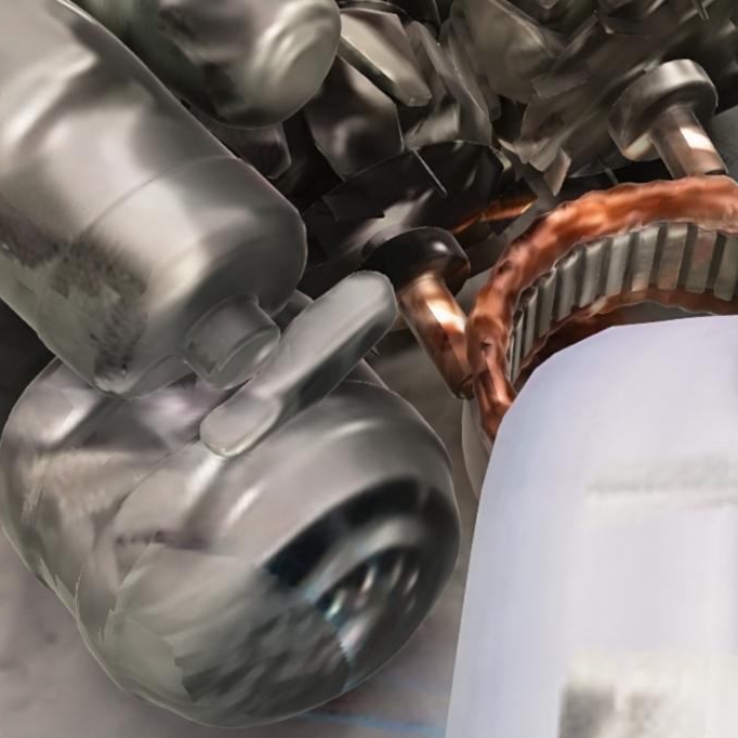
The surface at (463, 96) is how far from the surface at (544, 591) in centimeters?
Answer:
approximately 26.4 cm
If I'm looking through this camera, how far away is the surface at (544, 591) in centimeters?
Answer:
approximately 28.5 cm
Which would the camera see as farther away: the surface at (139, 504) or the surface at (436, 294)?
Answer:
the surface at (436, 294)
